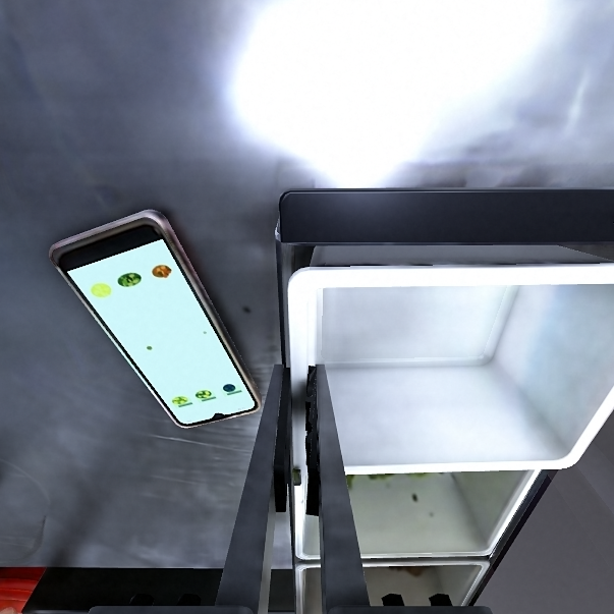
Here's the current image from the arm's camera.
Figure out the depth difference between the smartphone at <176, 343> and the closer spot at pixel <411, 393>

38 millimetres

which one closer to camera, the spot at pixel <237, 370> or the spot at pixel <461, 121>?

the spot at pixel <461, 121>

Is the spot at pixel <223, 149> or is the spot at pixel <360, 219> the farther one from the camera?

the spot at pixel <223, 149>

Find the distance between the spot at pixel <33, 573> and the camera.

1168 millimetres

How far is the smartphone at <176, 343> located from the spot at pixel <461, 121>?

216 millimetres

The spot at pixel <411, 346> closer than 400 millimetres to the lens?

yes

